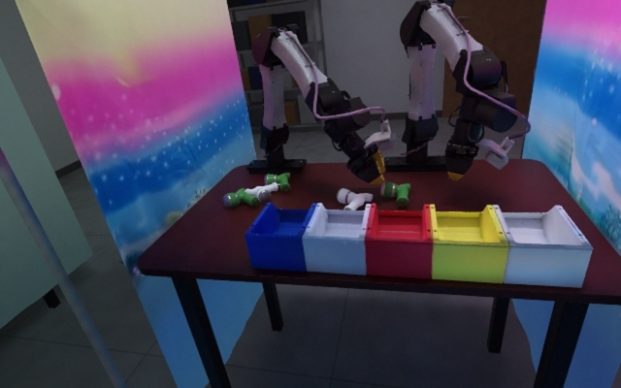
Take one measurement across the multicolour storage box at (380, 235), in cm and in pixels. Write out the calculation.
Actual span ≈ 61.1 cm
Opposite edges: (249, 228), (592, 248)
Span in pixels = sqrt((592 - 249)^2 + (248 - 228)^2) = 344 px
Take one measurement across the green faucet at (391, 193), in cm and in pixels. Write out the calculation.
Actual span ≈ 7.1 cm
Opposite edges: (380, 193), (407, 195)
Span in pixels = sqrt((407 - 380)^2 + (195 - 193)^2) = 27 px
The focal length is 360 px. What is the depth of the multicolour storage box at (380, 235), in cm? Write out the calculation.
Depth = focal length * actual span / span in pixels = 360 * 61.1 / 344 = 63.9 cm
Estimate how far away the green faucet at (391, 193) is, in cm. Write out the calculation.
Depth = focal length * actual span / span in pixels = 360 * 7.1 / 27 = 94.7 cm
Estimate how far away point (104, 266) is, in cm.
214.5
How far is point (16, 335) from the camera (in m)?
1.705
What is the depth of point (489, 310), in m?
1.512
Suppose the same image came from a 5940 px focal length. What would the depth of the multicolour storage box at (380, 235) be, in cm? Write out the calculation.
Depth = focal length * actual span / span in pixels = 5940 * 61.1 / 344 = 1055.0 cm
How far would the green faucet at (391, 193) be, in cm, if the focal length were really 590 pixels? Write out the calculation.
Depth = focal length * actual span / span in pixels = 590 * 7.1 / 27 = 155.1 cm
